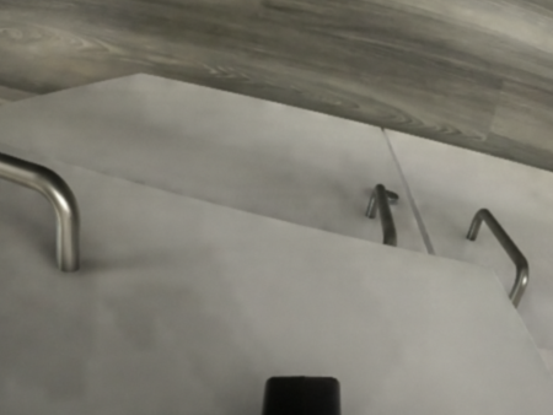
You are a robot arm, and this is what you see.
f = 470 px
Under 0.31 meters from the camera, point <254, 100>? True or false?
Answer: False.
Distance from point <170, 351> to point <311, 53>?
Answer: Roughly 0.757 meters.
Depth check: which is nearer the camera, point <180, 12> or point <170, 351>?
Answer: Point <170, 351>.
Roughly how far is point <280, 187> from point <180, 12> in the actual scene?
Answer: Roughly 0.581 meters.
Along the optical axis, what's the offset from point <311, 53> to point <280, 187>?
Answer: Roughly -0.428 meters.
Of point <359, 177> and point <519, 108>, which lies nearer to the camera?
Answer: Point <359, 177>.
